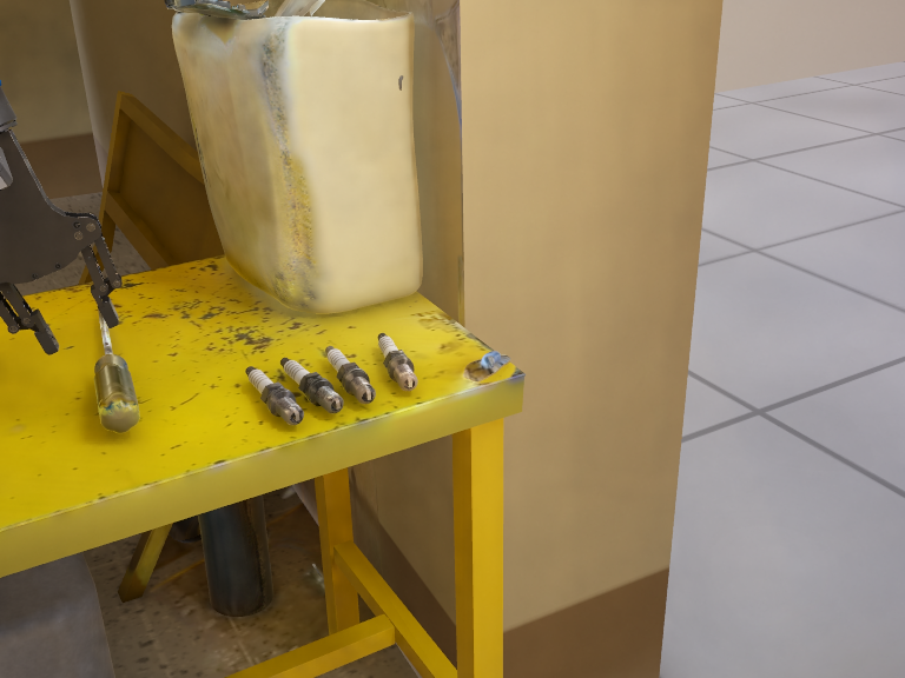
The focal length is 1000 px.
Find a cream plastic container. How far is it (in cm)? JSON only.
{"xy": [296, 184], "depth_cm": 81.7}
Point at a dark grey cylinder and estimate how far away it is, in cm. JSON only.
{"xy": [238, 577], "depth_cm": 133.5}
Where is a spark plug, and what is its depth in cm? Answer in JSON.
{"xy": [361, 390], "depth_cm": 72.7}
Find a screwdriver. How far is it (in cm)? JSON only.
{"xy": [113, 417], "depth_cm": 68.7}
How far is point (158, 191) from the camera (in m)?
1.610
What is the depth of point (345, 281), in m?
0.868
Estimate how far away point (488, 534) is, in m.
0.842
